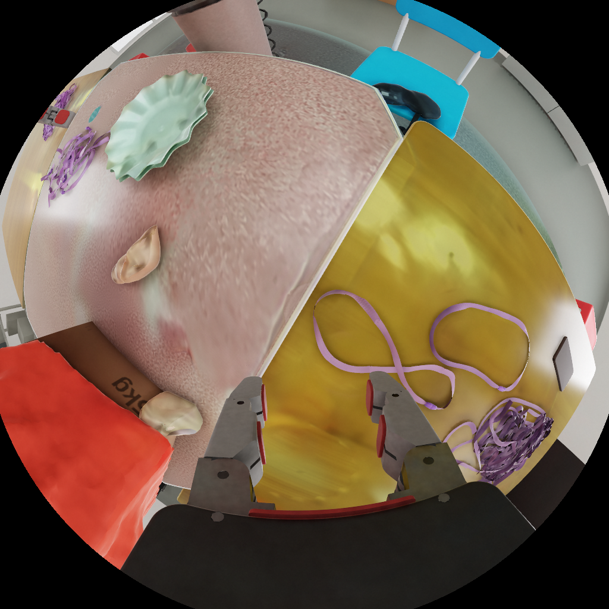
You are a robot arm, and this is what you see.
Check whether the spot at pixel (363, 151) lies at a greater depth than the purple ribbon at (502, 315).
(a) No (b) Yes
(a)
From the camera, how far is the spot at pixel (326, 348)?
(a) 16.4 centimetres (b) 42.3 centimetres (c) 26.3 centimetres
(c)
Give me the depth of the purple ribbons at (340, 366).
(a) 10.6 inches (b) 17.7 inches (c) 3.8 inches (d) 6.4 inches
(a)
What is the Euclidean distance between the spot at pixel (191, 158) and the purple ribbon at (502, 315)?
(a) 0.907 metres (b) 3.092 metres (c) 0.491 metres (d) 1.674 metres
(c)
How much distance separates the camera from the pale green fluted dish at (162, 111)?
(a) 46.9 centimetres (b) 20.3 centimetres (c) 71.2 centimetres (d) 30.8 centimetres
(b)
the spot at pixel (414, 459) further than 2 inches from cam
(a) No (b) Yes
(b)
